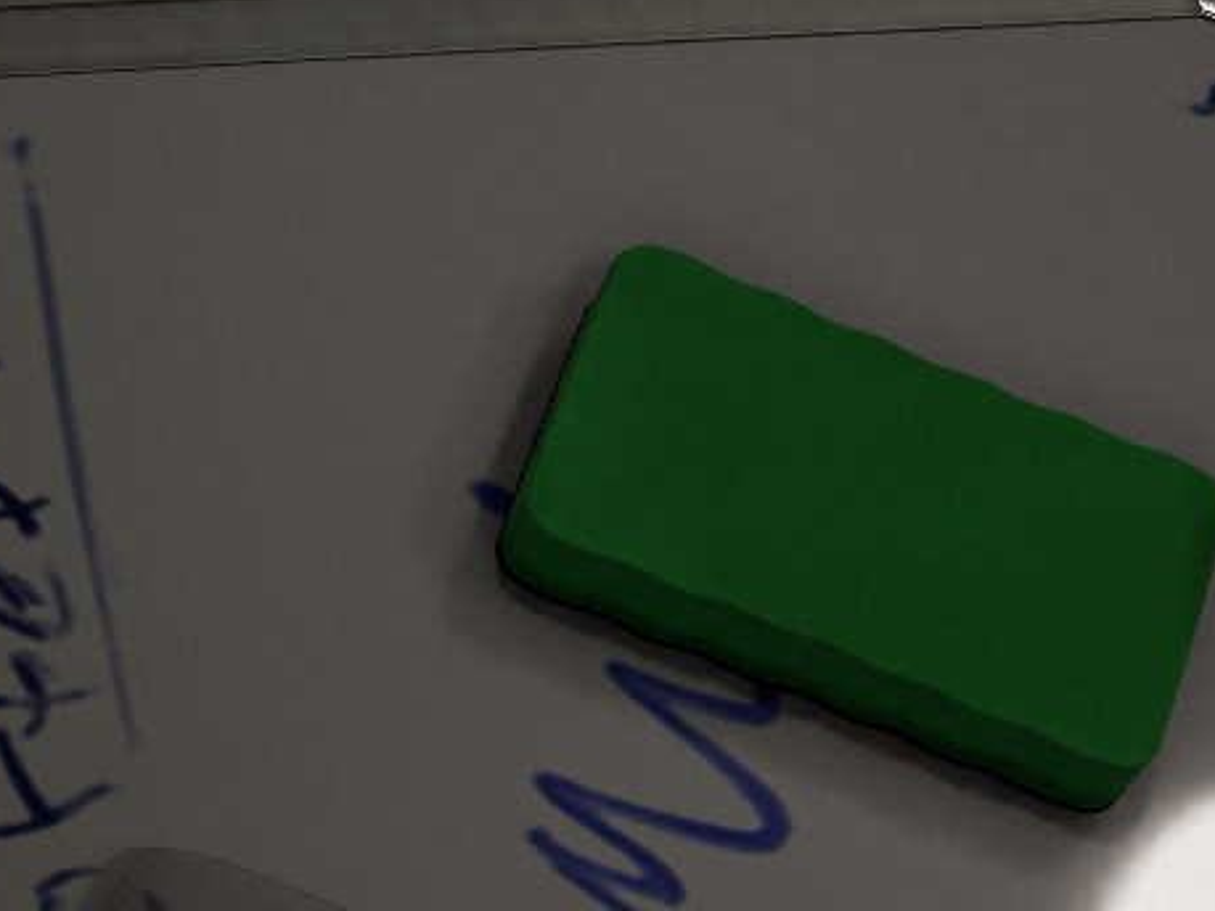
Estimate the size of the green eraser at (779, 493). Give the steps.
Actual size ≈ 10.5 cm
Opposite edges: (548, 400), (1187, 659)
Size in pixels = √((1187 - 548)² + (659 - 400)²) = 689 px
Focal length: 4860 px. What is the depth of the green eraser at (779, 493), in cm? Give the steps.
Distance from the camera = focal length × actual size / size in pixels = 4860 × 10.5 / 689 = 74.1 cm
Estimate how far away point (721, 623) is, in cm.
73.3
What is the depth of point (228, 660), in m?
0.72
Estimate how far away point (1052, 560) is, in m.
0.75
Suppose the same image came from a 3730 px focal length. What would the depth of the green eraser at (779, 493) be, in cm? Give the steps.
Distance from the camera = focal length × actual size / size in pixels = 3730 × 10.5 / 689 = 56.8 cm
